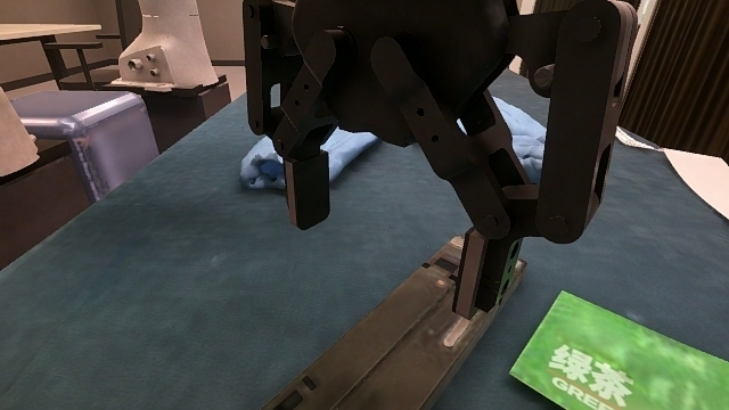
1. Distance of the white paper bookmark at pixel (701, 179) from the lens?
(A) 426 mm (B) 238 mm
A
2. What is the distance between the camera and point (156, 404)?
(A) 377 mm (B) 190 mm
B
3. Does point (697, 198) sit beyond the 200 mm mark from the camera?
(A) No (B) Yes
B
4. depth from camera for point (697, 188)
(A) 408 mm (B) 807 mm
A
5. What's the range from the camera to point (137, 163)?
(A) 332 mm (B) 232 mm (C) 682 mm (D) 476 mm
C
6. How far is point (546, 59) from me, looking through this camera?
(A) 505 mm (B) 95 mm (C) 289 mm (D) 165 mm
B
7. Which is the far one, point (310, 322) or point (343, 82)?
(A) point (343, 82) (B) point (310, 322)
B
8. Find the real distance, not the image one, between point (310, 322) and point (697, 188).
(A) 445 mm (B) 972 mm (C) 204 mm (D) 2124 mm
A
